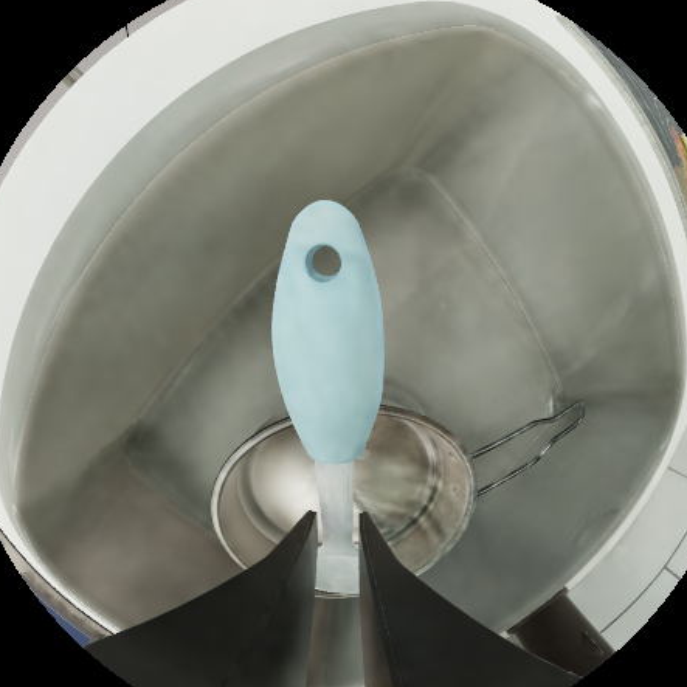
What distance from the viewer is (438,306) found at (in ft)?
0.34

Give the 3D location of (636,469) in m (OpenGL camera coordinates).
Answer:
(0.125, -0.052, -0.059)

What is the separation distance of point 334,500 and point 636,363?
0.420ft

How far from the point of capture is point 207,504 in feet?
0.34

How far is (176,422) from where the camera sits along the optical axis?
97 mm

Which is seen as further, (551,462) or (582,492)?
(551,462)

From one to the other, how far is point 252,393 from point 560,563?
0.14m

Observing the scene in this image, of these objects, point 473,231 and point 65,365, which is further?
point 473,231

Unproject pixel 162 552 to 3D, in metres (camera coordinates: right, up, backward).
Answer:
(-0.080, -0.090, -0.076)

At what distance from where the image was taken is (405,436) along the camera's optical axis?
0.11 meters

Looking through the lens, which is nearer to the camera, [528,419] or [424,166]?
[424,166]

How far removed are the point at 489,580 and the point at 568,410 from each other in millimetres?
83

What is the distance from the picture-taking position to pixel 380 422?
0.345ft

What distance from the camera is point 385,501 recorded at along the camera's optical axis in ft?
0.36

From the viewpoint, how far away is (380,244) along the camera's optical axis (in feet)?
0.32

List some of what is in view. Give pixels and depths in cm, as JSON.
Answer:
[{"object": "ladle", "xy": [326, 338], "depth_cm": 4.3}]

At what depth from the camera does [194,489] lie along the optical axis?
0.10 meters
